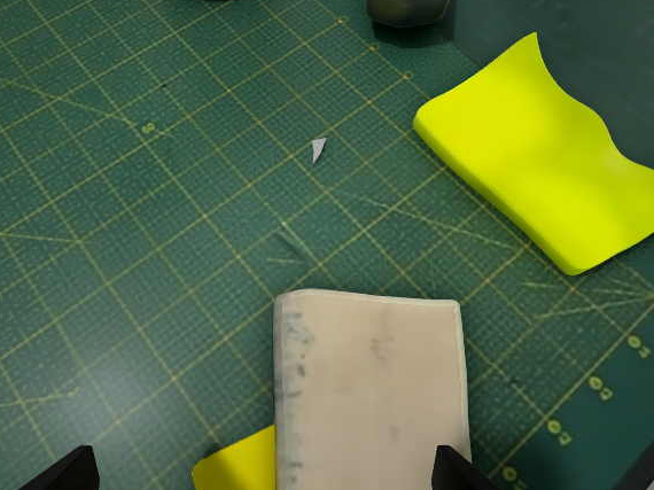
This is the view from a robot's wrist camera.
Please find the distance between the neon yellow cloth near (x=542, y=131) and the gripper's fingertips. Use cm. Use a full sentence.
The neon yellow cloth near (x=542, y=131) is located 19.3 centimeters from the end effector's fingertips.
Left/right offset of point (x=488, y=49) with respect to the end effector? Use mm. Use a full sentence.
The lateral offset of point (x=488, y=49) from the gripper fingertips is 113 millimeters to the right.
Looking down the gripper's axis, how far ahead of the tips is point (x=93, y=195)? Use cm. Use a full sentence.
The along-axis distance from the fingertips to point (x=93, y=195) works out to 11.1 centimeters.
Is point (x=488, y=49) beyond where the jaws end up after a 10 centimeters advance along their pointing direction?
Yes.
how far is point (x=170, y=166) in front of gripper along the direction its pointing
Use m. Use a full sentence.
The forward offset of point (x=170, y=166) from the gripper's fingertips along the gripper's axis is 0.122 meters.
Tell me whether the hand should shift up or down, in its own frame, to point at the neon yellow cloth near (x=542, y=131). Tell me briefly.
You'd move up.
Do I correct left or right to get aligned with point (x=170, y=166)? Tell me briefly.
To reach point (x=170, y=166), the hand has to go left.
